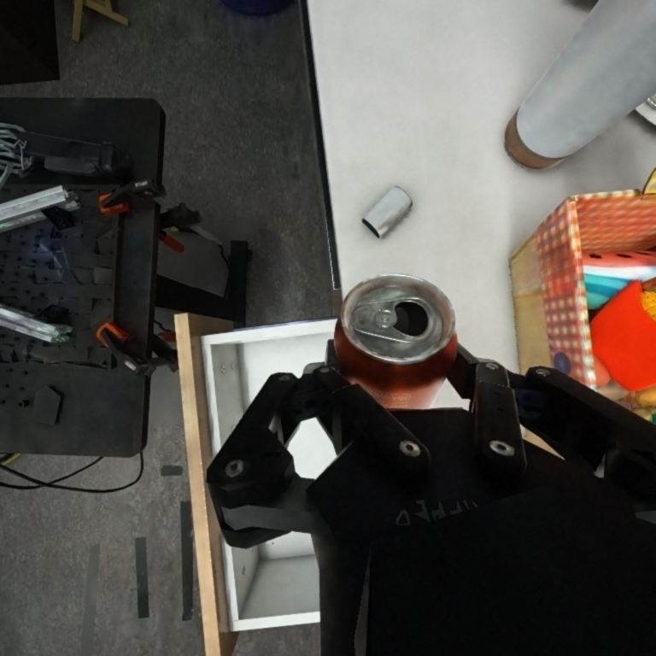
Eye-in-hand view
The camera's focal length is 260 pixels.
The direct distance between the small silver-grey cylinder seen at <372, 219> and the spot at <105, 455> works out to 0.54m.
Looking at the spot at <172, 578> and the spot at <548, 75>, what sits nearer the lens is the spot at <548, 75>.
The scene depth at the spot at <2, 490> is 1.16m.
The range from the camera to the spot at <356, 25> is 0.30m.
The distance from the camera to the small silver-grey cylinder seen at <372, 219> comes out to 0.28m.
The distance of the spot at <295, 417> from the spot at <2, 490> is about 1.91m.
